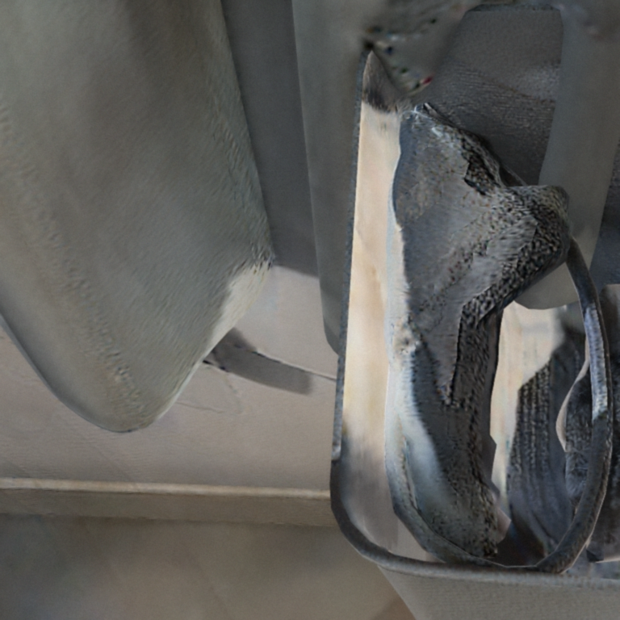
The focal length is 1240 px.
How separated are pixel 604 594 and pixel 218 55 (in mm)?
344

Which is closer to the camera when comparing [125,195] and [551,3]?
[551,3]

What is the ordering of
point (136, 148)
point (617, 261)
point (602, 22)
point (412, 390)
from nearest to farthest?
point (412, 390), point (602, 22), point (136, 148), point (617, 261)

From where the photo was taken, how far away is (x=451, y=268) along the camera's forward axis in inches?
19.56

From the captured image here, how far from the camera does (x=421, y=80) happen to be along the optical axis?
56.7 cm

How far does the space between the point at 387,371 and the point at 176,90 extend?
0.577 ft

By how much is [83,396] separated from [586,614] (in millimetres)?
402

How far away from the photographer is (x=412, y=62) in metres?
0.553

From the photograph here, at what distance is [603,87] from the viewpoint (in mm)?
551

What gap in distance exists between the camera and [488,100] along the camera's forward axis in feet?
1.893

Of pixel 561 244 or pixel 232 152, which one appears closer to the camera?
pixel 561 244

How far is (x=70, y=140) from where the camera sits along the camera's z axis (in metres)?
0.557

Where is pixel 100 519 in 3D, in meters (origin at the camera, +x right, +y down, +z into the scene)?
(-0.232, 0.232, 1.366)

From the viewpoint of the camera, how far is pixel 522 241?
0.500 metres

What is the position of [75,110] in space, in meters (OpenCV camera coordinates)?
(-0.104, -0.088, 0.546)

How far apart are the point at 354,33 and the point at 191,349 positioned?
0.313m

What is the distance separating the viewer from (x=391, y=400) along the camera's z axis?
1.590 feet

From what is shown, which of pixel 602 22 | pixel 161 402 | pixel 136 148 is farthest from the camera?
pixel 161 402

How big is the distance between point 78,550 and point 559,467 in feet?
2.666

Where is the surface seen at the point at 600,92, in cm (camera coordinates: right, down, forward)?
(13.0, -9.8, 55.4)

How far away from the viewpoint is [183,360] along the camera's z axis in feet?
2.590

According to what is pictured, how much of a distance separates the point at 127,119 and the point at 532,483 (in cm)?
28.5

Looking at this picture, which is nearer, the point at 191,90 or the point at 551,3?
the point at 551,3
